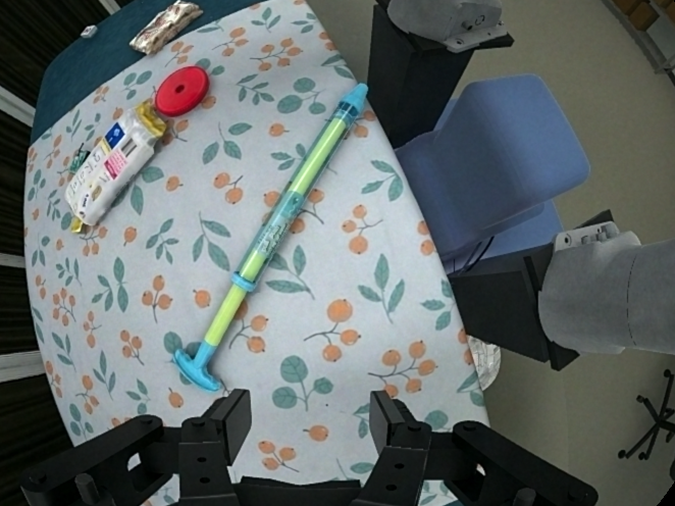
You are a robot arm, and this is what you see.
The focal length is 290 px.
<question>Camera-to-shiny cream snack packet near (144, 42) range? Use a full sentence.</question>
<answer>The distance from the camera to the shiny cream snack packet near (144, 42) is 0.362 m.</answer>
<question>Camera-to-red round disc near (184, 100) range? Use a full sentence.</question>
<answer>The distance from the camera to the red round disc near (184, 100) is 0.360 m.</answer>
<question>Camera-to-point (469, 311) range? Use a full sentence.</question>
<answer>The distance from the camera to point (469, 311) is 0.562 m.</answer>
